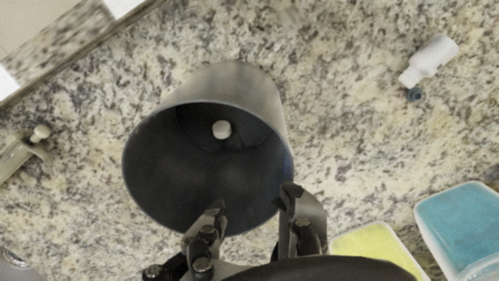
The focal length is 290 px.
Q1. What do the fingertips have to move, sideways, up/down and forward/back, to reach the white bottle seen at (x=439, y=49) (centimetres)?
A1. Right by 20.6 centimeters, then up by 11.2 centimeters, then forward by 14.5 centimeters.

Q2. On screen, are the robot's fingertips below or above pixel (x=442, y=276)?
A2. Above.

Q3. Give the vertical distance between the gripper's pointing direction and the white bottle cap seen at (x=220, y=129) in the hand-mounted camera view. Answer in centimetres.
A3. Up by 1.6 centimeters.

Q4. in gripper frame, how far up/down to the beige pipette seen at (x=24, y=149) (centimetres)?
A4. Down by 1.1 centimeters.

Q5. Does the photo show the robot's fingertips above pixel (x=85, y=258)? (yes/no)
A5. Yes.

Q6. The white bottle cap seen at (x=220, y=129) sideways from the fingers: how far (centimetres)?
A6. Left by 3.7 centimeters.

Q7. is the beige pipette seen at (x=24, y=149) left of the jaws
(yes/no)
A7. Yes.

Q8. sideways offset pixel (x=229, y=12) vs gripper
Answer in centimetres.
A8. Left by 2.4 centimeters.

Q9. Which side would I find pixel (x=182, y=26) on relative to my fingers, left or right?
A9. Left.

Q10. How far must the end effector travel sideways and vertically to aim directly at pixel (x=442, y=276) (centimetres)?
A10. Right by 29.6 centimeters, then down by 22.1 centimeters.

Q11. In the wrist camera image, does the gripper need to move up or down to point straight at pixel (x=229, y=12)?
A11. Up.

